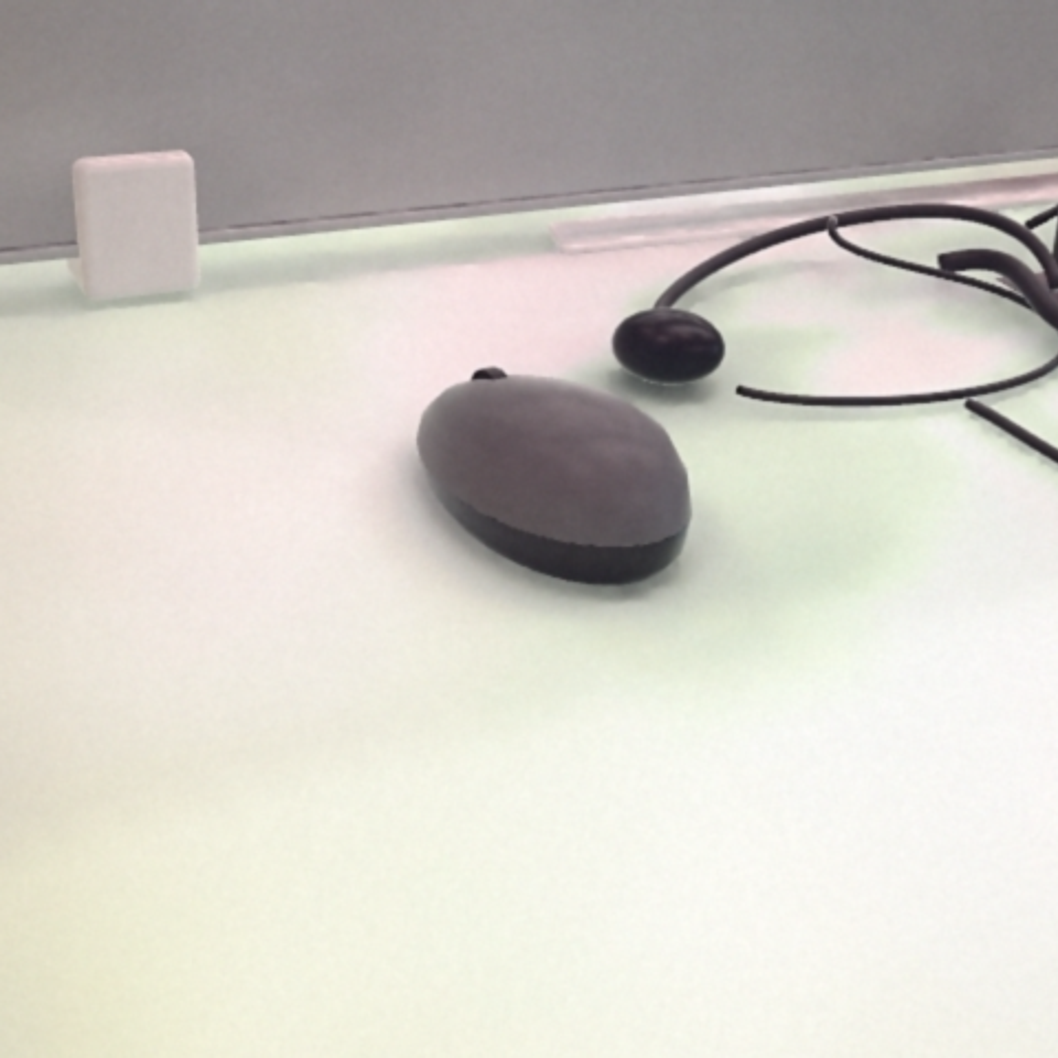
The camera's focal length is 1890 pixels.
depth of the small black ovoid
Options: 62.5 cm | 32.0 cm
62.5 cm
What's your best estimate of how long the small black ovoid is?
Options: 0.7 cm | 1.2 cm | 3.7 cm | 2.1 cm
3.7 cm
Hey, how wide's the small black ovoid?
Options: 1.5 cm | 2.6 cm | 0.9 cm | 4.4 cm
2.6 cm
